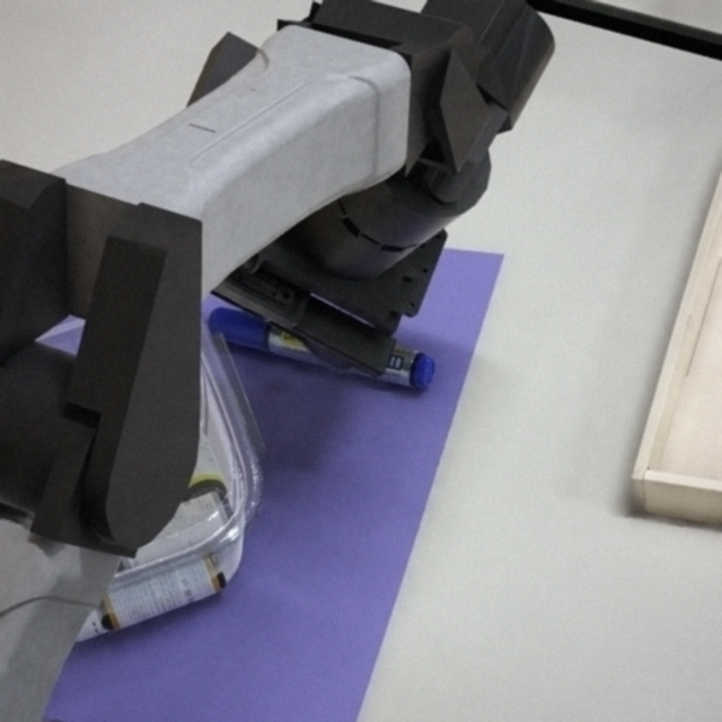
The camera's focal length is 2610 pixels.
(1) Less than 0.84 metres between the lens and the white vial at (x=194, y=591)?
Solution: No
(2) How far off is the spot at pixel (x=375, y=167) from whoever took this picture?
Solution: ~1.10 metres
(3) Given the spot at pixel (x=433, y=36) and the spot at pixel (x=549, y=558), return the one closer to the camera.
Solution: The spot at pixel (x=433, y=36)
(4) What's nearer the camera in this picture, the spot at pixel (x=10, y=273) or the spot at pixel (x=332, y=421)?
Solution: The spot at pixel (x=10, y=273)
(5) How far into the scene is the spot at pixel (x=56, y=121), counting from the camera?
Solution: ~1.56 metres
